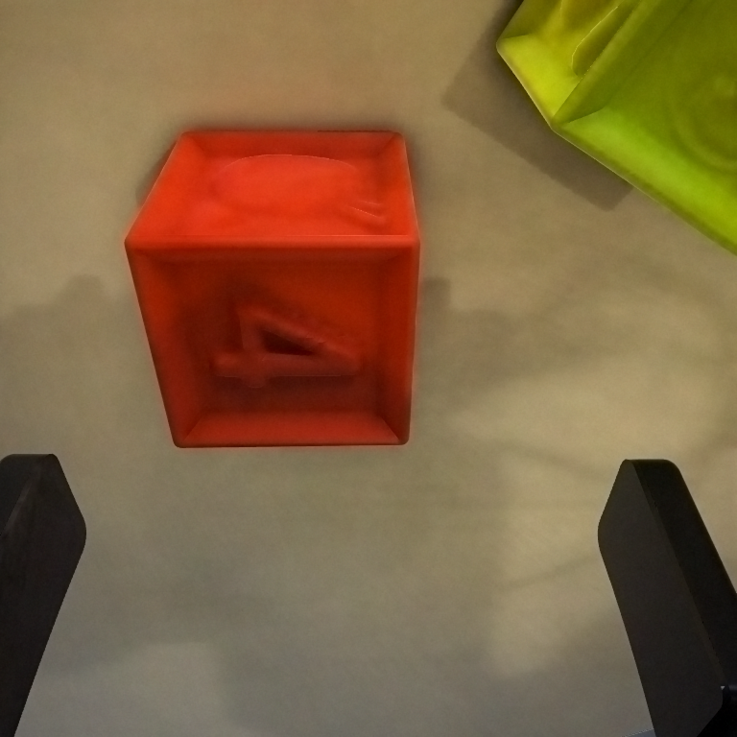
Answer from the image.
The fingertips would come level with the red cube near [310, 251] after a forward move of 2.6 cm.
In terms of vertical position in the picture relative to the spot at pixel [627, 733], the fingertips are further up.
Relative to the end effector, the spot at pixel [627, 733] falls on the right.
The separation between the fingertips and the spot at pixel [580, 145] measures 6.3 cm.
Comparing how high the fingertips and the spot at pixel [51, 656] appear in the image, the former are higher.
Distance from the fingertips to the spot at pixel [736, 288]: 14.2 cm.
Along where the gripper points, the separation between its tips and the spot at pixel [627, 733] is 7.5 cm.
